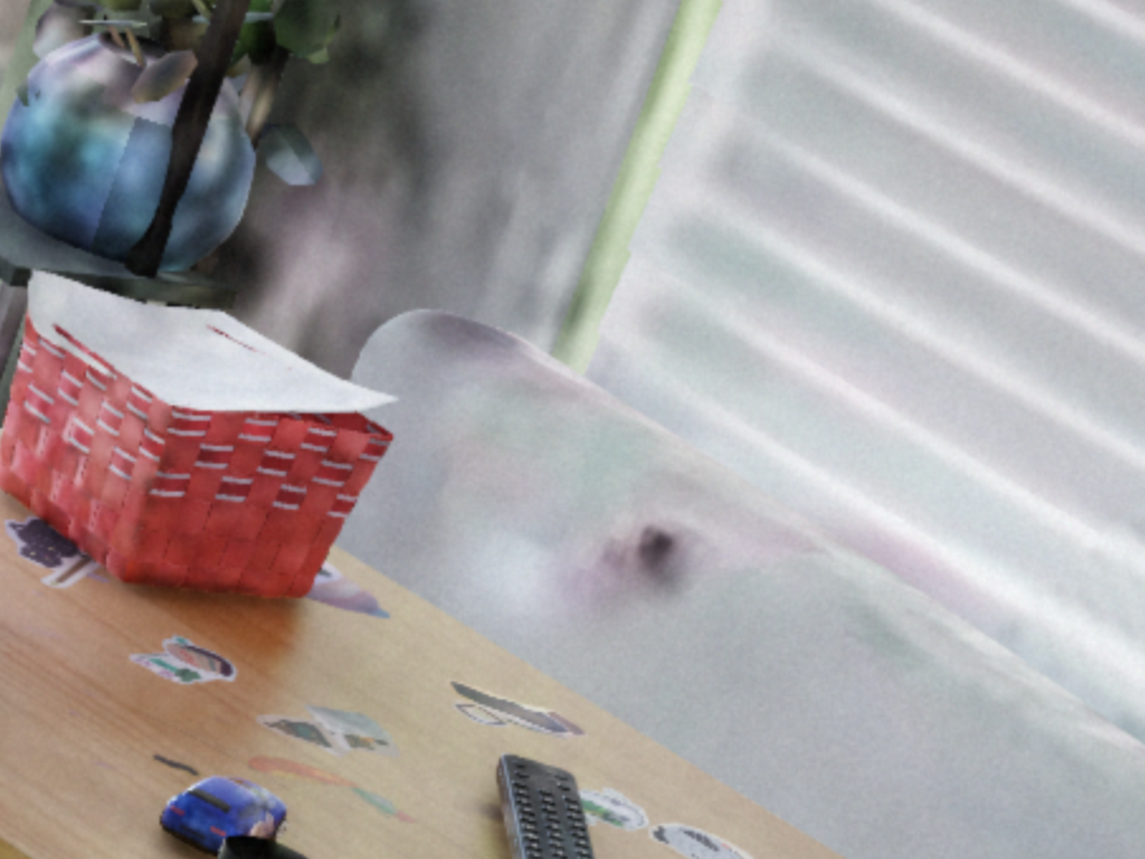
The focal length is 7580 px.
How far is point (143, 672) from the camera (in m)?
3.261
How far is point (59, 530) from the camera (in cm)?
340.6
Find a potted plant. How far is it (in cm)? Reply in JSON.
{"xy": [82, 102], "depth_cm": 500.5}
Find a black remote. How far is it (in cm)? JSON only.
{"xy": [545, 847], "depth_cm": 316.8}
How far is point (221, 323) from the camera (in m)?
3.496
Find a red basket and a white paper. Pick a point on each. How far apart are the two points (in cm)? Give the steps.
Red basket: at (143, 480), depth ~ 335.3 cm
White paper: at (112, 323), depth ~ 344.3 cm
Difference in the image plane ~ 7.5 cm
Depth difference = 344.3 - 335.3 = 9.0 cm
Total distance = sqrt(difference in the image plane**2 + depth difference**2) = sqrt(7.5**2 + 9.0**2) = 11.7 cm
